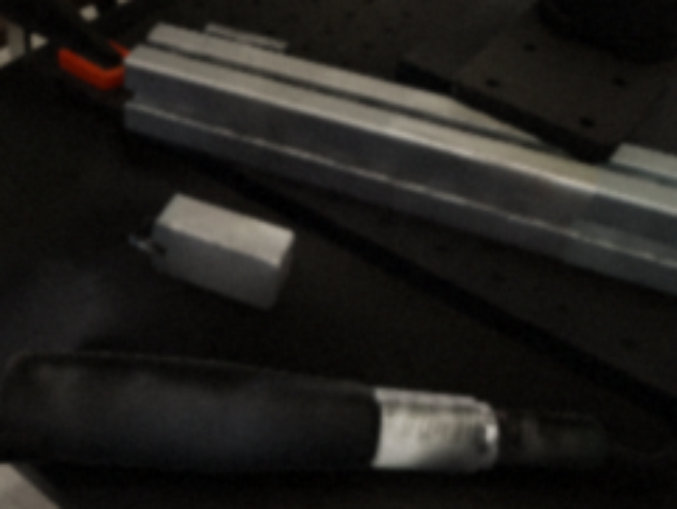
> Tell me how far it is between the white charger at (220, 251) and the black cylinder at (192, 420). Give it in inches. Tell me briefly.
~3.2 in
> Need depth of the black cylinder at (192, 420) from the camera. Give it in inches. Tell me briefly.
The depth is 9.1 in.
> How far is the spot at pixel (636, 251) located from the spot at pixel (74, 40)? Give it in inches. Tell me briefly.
The distance is about 11.0 in.
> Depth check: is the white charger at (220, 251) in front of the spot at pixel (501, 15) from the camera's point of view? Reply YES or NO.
YES
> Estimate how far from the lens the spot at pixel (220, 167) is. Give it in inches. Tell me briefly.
13.8 in or so.
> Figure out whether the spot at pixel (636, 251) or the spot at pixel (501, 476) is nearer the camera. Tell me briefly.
Pretty sure it's the spot at pixel (501, 476).
